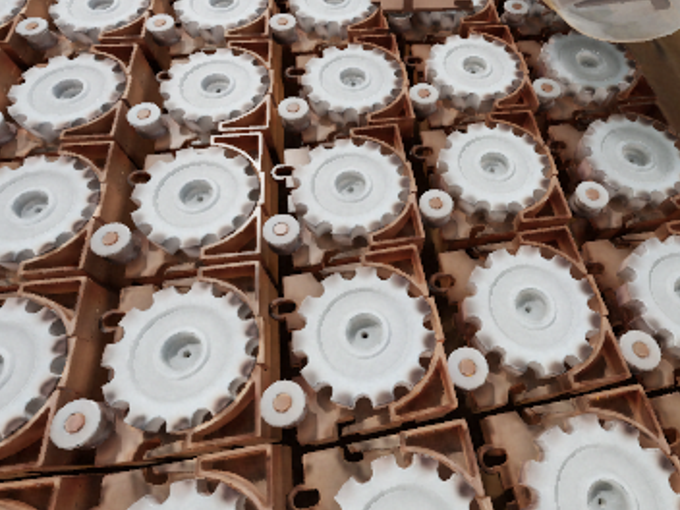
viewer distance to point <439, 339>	5.0 inches.
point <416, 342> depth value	5.0 inches.
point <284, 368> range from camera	6.1 inches.
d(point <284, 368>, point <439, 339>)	2.5 inches.
